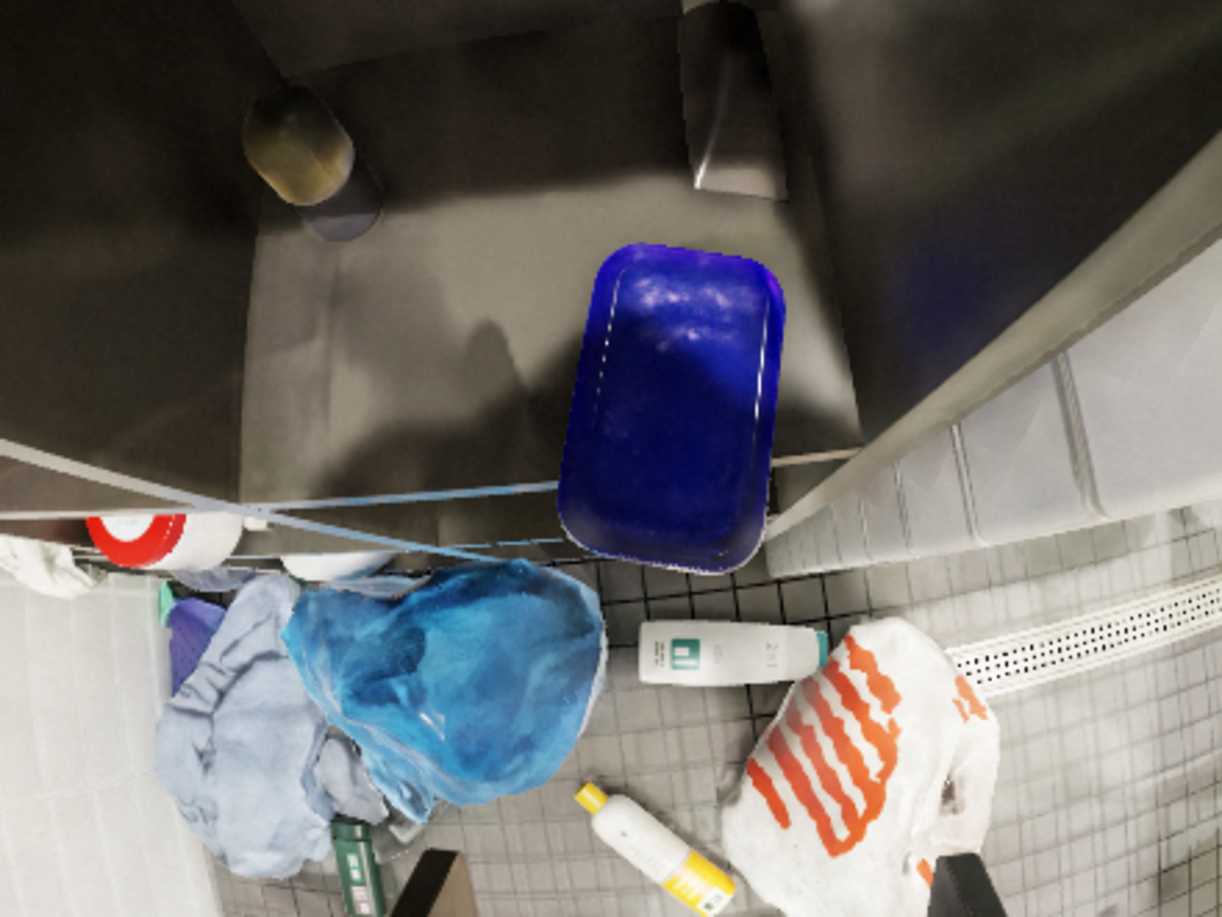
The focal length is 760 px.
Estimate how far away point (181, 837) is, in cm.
66.7
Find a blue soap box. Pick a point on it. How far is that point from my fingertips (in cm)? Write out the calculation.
Where the fingertips would meet: at (701, 871), depth ≈ 11.5 cm
Blue soap box: at (651, 357), depth ≈ 23.5 cm
Ahead = object depth - fingertip depth = 23.5 - 11.5 = 12.0 cm
Right of the fingertips ≈ -1.8 cm
Down from the fingertips ≈ -9.3 cm
Total distance = sqrt(ahead^2 + right^2 + down^2) = sqrt(12.0^2 + (-1.8)^2 + (-9.3)^2) = 15.3 cm
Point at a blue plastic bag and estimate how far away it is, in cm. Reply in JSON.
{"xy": [490, 659], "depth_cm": 61.8}
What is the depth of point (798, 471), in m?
0.407
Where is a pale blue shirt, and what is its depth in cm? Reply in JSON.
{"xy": [234, 779], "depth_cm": 62.7}
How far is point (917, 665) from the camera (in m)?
0.744
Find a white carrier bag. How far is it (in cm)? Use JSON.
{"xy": [820, 804], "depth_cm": 61.8}
